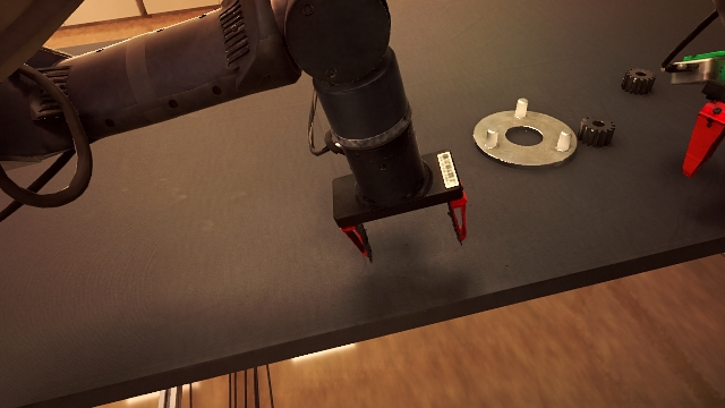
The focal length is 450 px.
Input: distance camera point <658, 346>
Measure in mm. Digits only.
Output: 1351
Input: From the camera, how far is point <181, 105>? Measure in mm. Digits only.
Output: 292
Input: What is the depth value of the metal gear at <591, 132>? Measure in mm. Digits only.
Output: 603
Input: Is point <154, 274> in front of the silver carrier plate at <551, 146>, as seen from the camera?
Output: yes
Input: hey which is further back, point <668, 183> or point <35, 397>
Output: point <668, 183>
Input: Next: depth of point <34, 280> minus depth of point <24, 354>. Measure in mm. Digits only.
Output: 69
